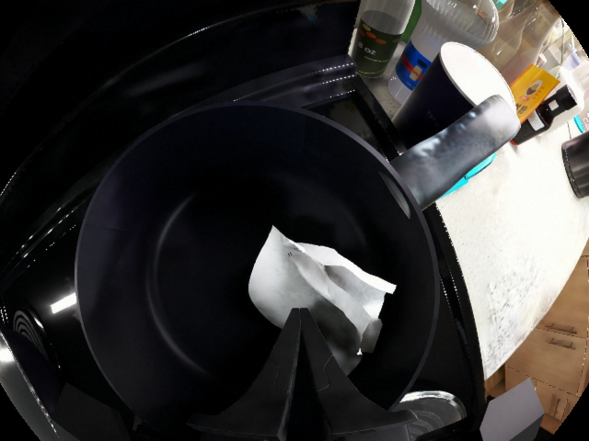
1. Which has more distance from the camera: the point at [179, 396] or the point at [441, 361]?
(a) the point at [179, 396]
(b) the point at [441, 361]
b
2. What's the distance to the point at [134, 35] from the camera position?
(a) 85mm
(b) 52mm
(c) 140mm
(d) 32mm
a
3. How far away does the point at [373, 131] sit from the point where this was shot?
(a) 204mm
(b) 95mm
a
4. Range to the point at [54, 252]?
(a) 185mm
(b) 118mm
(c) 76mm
a
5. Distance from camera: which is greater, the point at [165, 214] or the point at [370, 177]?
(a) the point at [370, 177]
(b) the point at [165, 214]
b
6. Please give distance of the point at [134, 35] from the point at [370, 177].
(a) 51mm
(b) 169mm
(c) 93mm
b
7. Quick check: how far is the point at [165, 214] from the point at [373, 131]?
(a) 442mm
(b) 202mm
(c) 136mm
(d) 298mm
b
